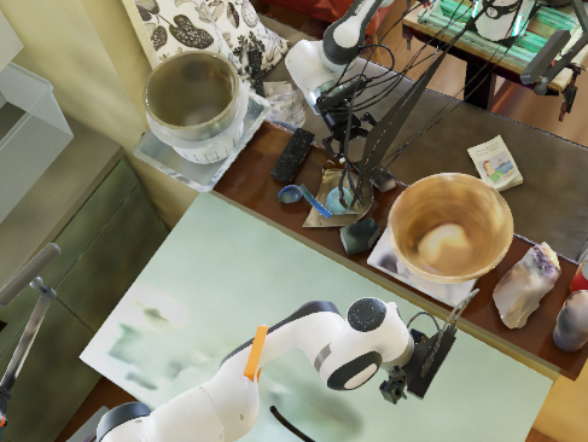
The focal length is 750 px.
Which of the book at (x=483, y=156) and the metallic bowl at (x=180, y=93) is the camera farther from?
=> The book
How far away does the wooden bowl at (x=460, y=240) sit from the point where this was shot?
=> About 1.82 m
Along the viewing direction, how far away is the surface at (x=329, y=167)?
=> About 1.98 m
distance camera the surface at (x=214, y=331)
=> About 1.97 m
